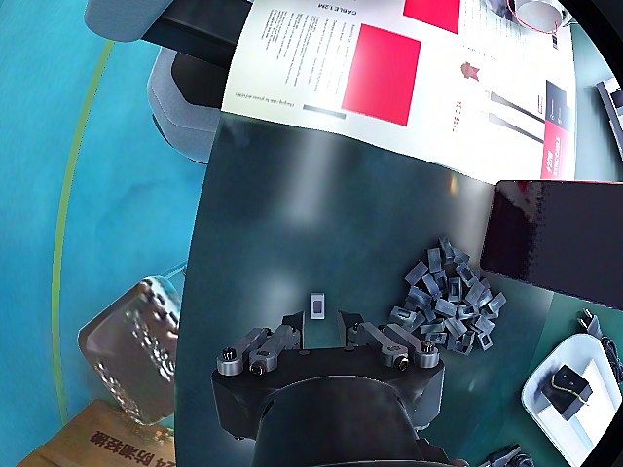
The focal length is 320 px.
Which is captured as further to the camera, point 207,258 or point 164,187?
point 164,187

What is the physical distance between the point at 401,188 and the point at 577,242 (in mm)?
144

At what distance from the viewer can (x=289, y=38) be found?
24.0 centimetres

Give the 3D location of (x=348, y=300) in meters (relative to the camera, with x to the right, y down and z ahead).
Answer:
(0.029, 0.054, 0.253)

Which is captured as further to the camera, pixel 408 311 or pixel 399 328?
pixel 408 311

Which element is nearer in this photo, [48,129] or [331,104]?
[331,104]

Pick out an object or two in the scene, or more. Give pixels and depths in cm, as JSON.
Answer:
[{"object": "small grey rectangular block", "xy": [316, 306], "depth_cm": 25.0}]

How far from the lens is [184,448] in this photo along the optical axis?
25.9cm

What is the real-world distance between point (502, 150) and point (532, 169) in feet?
0.130

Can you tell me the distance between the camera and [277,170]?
0.247 m

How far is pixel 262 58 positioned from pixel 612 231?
295mm

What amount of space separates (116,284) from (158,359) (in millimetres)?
548

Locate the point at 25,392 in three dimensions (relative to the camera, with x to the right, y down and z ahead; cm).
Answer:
(-147.2, 82.0, 102.4)

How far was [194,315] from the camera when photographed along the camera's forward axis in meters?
0.252

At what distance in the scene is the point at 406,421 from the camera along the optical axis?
2.84 inches

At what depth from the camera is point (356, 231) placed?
0.250 meters

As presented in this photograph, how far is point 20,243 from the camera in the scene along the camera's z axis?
98.8cm

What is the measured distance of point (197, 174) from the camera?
3.237 ft
